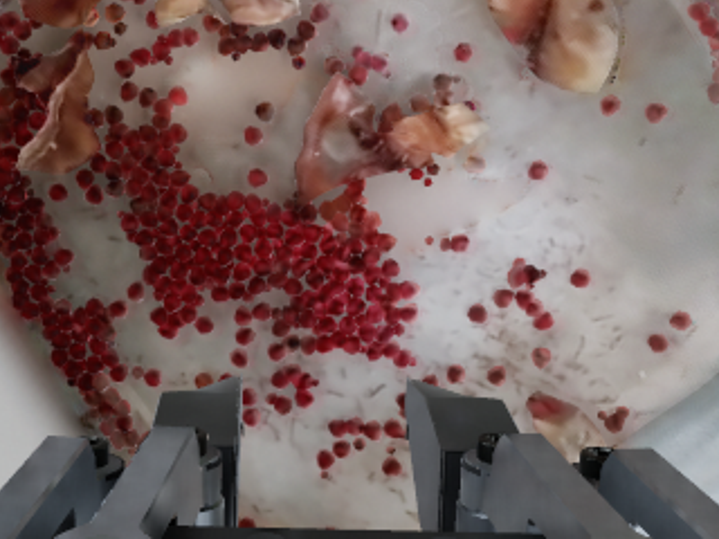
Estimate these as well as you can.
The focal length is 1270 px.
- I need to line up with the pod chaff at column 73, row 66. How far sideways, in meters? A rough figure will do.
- 0.06 meters to the left
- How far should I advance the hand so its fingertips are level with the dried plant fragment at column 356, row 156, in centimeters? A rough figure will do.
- 7 centimeters
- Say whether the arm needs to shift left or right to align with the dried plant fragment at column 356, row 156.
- Right
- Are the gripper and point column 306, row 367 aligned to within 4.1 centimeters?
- Yes
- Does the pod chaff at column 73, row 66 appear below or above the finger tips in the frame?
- Above
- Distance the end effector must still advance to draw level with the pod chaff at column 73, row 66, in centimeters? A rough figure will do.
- 7 centimeters
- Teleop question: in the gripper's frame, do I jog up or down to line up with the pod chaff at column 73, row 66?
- Up
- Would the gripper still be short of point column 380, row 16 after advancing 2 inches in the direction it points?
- Yes
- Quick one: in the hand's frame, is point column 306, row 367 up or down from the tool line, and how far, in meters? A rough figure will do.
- 0.02 meters down
